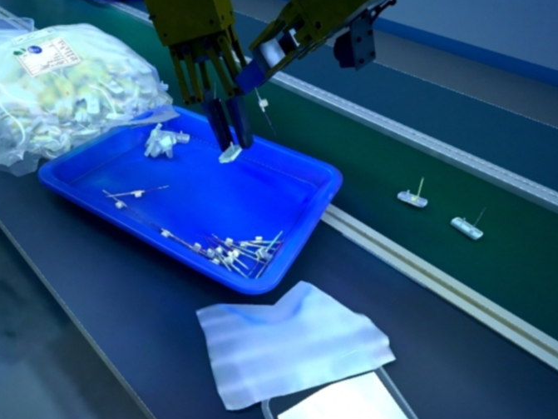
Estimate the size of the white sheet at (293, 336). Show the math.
Physical size ≈ 16.9 cm
Endpoints: (210, 361), (365, 315)
Size in the image = sqrt((365 - 210)^2 + (361 - 315)^2) = 162 px
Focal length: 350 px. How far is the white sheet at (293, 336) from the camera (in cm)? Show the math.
Distance from the camera = focal length * physical size / size in the image = 350 * 16.9 / 162 = 36.5 cm
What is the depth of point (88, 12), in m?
1.109
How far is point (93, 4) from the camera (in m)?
1.176
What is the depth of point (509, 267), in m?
0.475
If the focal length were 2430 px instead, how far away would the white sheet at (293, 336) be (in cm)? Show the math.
Distance from the camera = focal length * physical size / size in the image = 2430 * 16.9 / 162 = 253.5 cm
